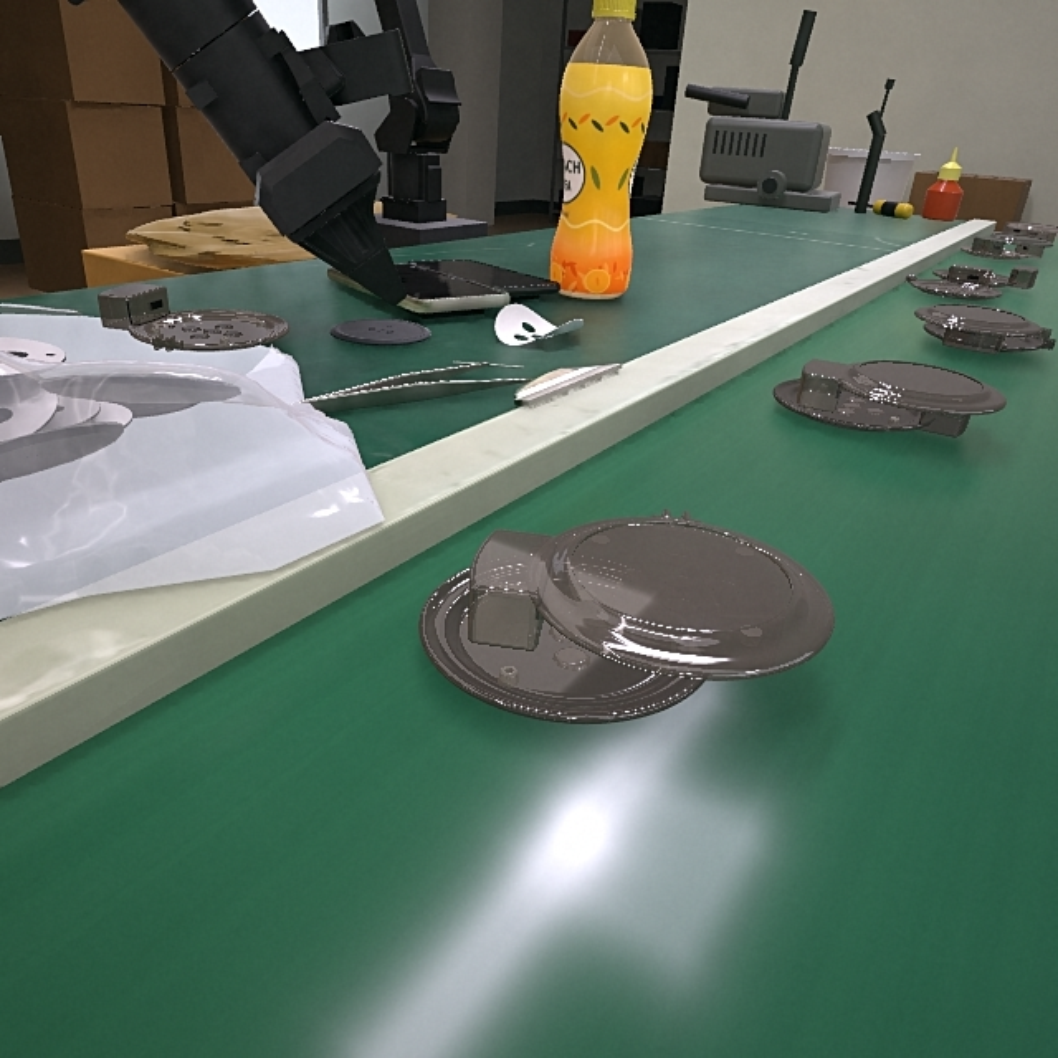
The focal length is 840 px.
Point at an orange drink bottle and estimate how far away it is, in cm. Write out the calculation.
Position in the image: (612, 48)
Opposite edges: (563, 155), (638, 160)
Span in pixels = sqrt((638 - 563)**2 + (160 - 155)**2) = 75 px
Real span ~ 5.7 cm
Distance from the camera = focal length * real span / span in pixels = 840 * 5.7 / 75 = 63.8 cm
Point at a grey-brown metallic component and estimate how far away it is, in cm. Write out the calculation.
Position in the image: (619, 584)
Opposite edges: (472, 558), (834, 620)
Span in pixels = sqrt((834 - 472)**2 + (620 - 558)**2) = 367 px
Real span ~ 10.6 cm
Distance from the camera = focal length * real span / span in pixels = 840 * 10.6 / 367 = 24.3 cm
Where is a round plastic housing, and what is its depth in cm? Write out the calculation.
Position in the image: (123, 301)
Opposite edges: (97, 301), (260, 345)
Span in pixels = sqrt((260 - 97)**2 + (345 - 301)**2) = 169 px
Real span ~ 10.4 cm
Distance from the camera = focal length * real span / span in pixels = 840 * 10.4 / 169 = 51.7 cm
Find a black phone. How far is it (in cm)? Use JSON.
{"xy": [428, 291], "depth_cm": 60.9}
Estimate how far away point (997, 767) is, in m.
0.22
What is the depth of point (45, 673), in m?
0.21
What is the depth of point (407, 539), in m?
0.30
